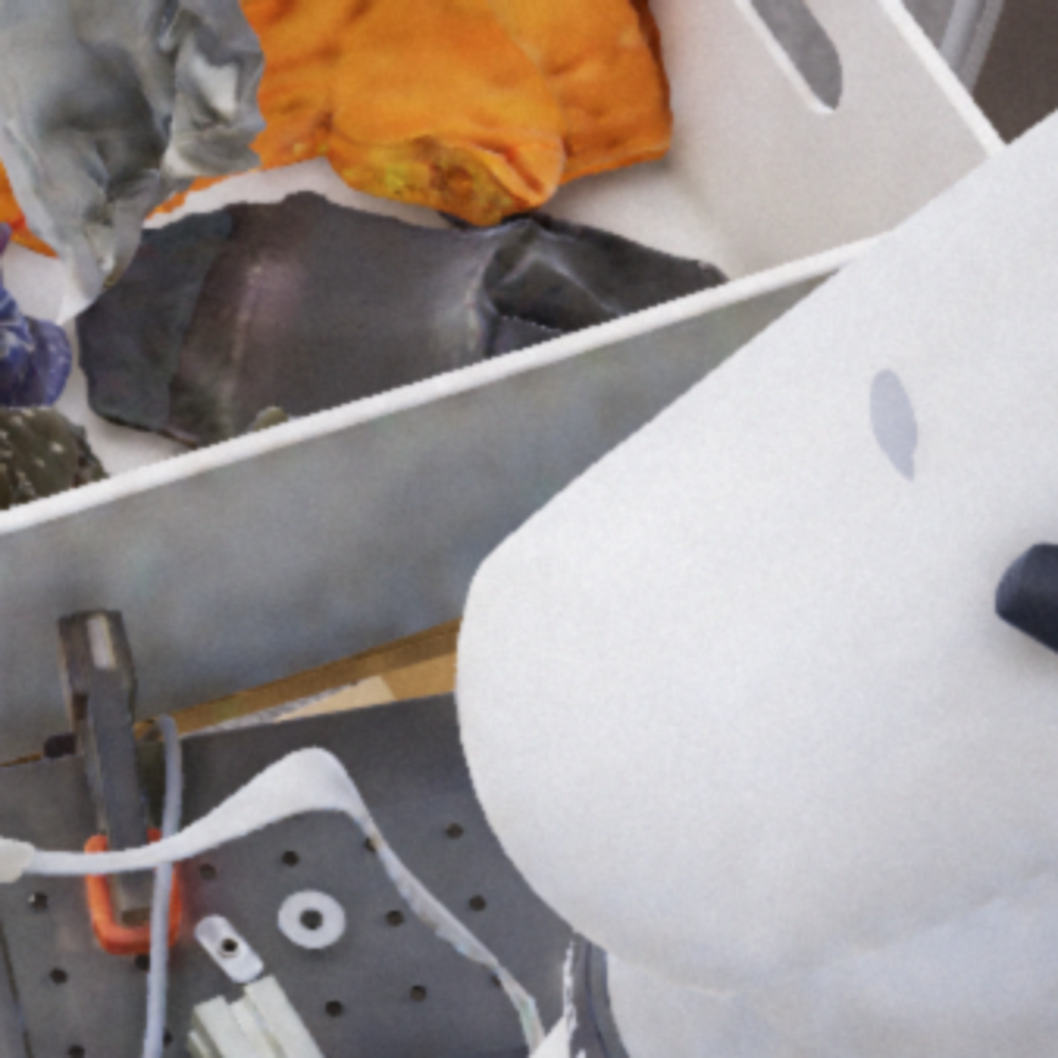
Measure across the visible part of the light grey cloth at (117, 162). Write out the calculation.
Real span ≈ 7.2 cm
Endpoints: (3, 162), (262, 162)
Span in pixels = 262 - 3 = 259 px
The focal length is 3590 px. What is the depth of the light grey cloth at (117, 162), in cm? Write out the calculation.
Depth = focal length * real span / span in pixels = 3590 * 7.2 / 259 = 99.8 cm
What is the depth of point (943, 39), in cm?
225.4
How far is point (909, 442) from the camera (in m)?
0.600
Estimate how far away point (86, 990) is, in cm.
103.6
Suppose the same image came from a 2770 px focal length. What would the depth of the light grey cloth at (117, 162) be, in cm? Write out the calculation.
Depth = focal length * real span / span in pixels = 2770 * 7.2 / 259 = 77.0 cm
